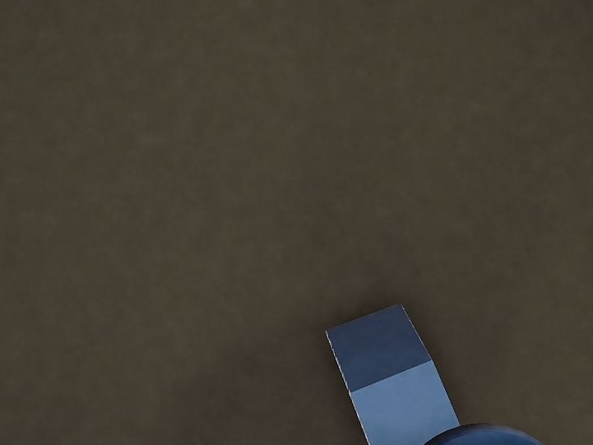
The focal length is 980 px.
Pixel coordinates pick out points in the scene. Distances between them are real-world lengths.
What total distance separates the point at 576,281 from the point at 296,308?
36mm

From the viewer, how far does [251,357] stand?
12.7 cm

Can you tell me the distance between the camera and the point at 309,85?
0.129 meters

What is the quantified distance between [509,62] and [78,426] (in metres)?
0.073

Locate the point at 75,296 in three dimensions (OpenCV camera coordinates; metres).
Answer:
(-0.029, 0.010, 0.128)

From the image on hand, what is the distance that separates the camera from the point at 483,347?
0.126 metres

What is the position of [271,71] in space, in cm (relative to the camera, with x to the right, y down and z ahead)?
(-0.3, -2.0, 12.9)

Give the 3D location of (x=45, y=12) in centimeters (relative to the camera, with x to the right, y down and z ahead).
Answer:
(-3.3, -2.8, 13.0)

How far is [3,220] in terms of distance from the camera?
12.8 centimetres

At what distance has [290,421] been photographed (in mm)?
126

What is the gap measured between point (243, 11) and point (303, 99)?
0.014 m

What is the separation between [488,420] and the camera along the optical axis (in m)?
0.126

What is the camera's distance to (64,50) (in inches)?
5.12

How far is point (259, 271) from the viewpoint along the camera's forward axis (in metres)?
0.127

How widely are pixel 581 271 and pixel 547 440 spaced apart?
22mm

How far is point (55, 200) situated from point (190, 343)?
2.6cm

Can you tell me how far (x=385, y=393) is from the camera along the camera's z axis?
0.100 m
